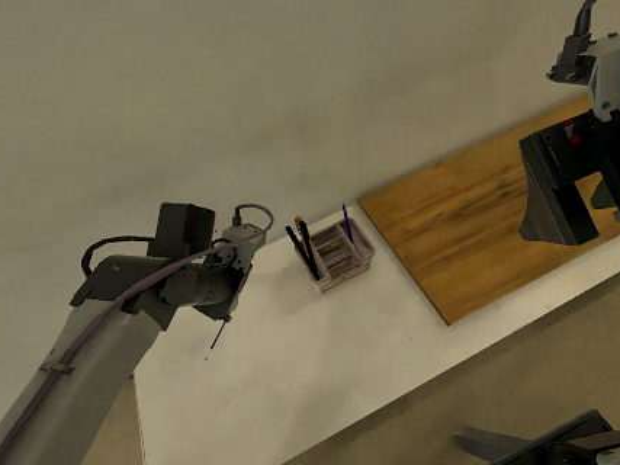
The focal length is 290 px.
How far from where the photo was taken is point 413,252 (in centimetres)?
62.6

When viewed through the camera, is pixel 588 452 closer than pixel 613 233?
Yes

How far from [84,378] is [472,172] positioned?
0.796m

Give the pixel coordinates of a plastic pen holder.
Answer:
(330, 255)

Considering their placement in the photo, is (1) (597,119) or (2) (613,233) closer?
(1) (597,119)

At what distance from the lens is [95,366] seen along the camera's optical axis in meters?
0.222

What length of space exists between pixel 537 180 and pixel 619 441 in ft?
1.089

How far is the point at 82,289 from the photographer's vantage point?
0.263 m

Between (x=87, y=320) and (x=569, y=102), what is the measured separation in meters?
1.128

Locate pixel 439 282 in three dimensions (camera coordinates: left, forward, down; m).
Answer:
(-0.261, 0.588, 0.101)

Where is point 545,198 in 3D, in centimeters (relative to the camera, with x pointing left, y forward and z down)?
(-20.4, 25.3, -3.0)

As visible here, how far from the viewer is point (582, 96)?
0.794m

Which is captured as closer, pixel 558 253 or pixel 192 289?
pixel 192 289

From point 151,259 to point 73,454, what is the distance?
0.156 metres

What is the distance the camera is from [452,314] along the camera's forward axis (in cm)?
55.5

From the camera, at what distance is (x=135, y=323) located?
250mm

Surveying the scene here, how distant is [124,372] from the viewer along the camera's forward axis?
24.8 centimetres

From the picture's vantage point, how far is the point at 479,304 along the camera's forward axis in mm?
559
